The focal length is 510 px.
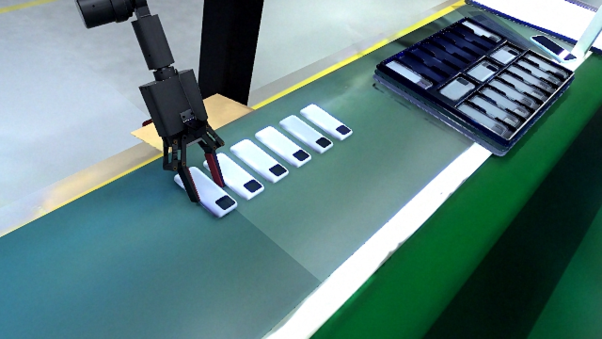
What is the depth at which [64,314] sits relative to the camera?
74.8cm

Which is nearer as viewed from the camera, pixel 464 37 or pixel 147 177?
pixel 147 177

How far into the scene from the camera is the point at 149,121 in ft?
7.110

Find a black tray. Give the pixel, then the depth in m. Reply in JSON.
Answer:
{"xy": [390, 79], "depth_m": 1.367}

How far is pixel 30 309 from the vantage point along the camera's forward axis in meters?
0.744

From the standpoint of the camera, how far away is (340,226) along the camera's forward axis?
3.225ft

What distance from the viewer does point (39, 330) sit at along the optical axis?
724 mm

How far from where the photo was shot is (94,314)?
758 mm

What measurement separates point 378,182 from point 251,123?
314 mm

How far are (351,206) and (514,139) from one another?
20.10 inches

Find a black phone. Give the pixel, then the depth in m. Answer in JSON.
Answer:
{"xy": [542, 43], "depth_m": 1.772}

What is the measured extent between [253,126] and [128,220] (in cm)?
37.2

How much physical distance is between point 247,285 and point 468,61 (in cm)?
100.8

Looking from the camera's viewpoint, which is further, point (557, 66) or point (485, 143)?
point (557, 66)

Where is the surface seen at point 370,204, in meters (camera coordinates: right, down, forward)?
(0.142, 0.072, 1.043)

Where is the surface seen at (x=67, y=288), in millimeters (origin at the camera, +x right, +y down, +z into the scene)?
(-358, 182, 778)

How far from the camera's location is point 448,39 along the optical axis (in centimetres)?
157.7

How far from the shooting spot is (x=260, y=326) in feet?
2.618

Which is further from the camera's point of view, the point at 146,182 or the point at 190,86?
the point at 146,182
